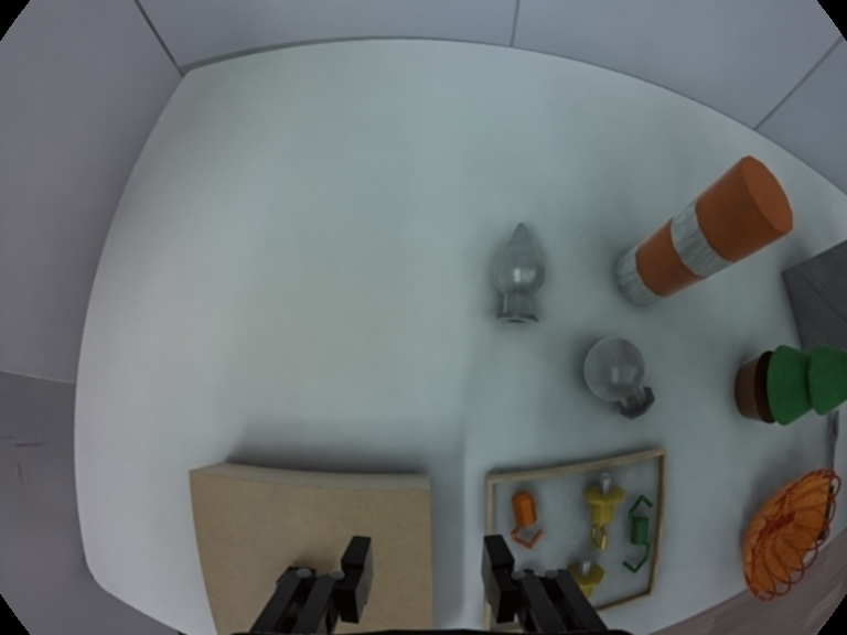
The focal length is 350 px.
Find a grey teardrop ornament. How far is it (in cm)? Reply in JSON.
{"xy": [525, 281], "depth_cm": 19.6}
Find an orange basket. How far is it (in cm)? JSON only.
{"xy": [767, 510], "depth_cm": 15.4}
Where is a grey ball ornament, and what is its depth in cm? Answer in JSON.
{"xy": [608, 374], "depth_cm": 17.9}
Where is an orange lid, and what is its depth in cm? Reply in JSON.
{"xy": [746, 208], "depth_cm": 10.4}
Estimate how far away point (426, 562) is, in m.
0.150
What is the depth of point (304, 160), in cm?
25.1
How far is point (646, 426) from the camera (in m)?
0.205
